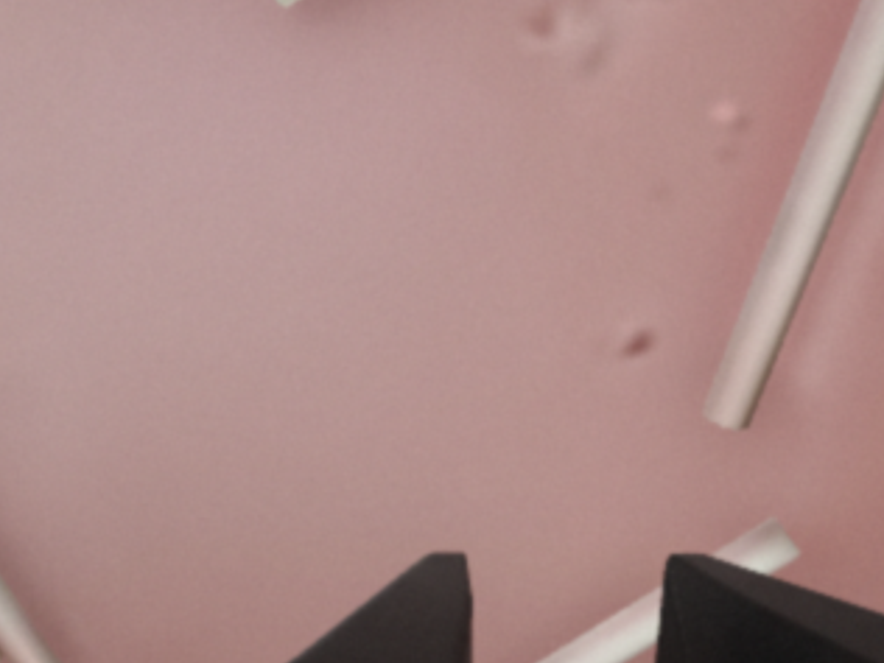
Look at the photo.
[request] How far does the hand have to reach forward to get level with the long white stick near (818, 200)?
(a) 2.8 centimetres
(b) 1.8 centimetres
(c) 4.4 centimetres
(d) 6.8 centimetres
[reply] c
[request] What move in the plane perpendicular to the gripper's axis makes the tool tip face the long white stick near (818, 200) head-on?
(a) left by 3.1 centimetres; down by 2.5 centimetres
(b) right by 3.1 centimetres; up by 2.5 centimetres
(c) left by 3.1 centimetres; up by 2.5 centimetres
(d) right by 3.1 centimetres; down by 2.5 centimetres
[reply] b
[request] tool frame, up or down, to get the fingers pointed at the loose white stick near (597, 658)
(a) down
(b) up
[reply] a
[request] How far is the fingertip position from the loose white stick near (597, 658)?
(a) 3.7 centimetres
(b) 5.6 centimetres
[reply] b
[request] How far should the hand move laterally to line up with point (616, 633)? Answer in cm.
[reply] right by 1.3 centimetres
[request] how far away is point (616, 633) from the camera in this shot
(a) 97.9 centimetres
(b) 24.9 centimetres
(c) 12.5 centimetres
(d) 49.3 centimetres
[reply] c
